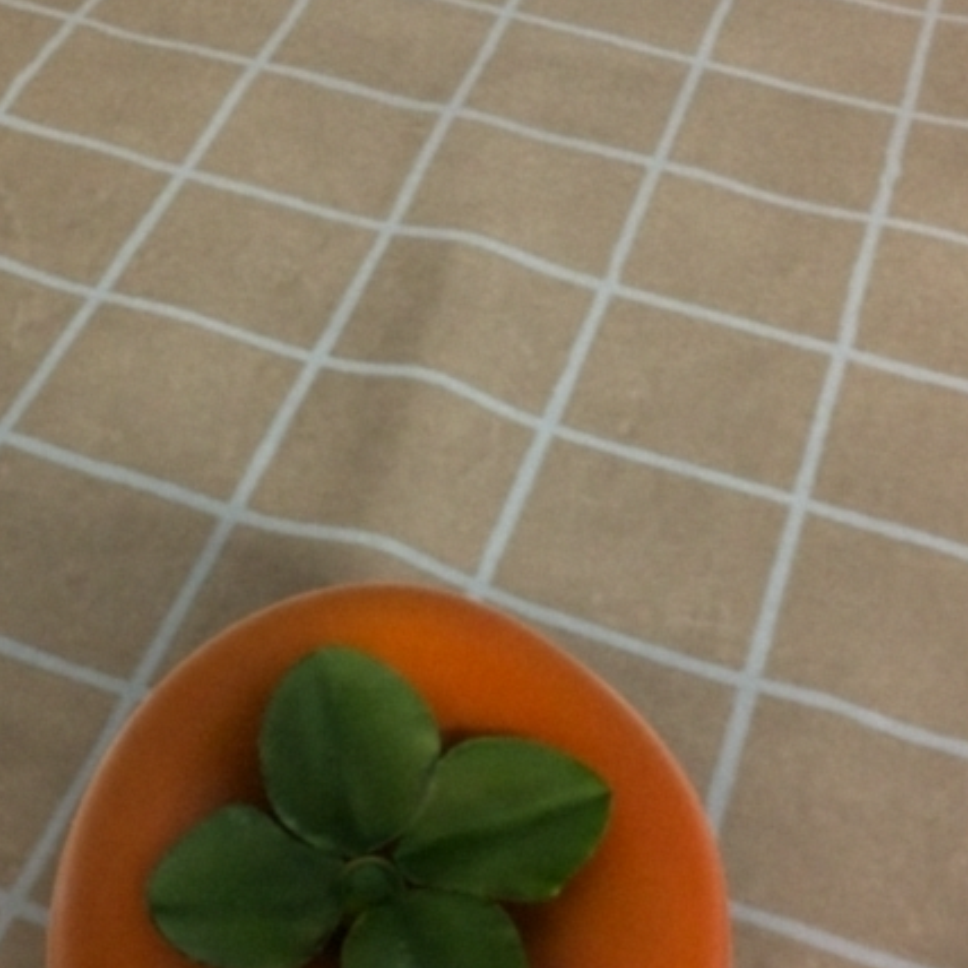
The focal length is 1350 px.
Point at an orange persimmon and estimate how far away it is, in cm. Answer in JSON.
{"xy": [385, 923], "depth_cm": 14.9}
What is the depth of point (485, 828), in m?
0.156
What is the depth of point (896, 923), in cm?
20.1
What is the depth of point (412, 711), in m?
0.158
